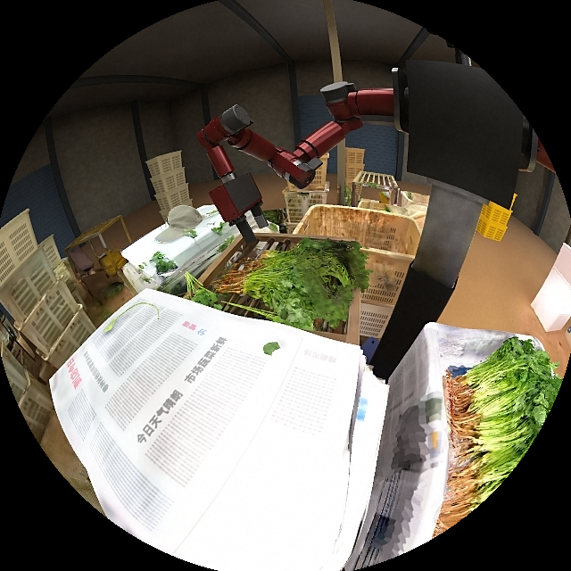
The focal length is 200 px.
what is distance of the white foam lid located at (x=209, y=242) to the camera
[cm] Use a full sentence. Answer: The camera sees the white foam lid located at (x=209, y=242) at a depth of 73.6 cm.
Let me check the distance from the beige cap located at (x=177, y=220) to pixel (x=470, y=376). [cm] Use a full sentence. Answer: The vector from the beige cap located at (x=177, y=220) to pixel (x=470, y=376) has a length of 103.4 cm.
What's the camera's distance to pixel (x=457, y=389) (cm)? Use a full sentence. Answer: Along the camera's viewing axis, pixel (x=457, y=389) is 26.1 cm out.
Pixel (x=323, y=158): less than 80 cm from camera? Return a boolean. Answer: false
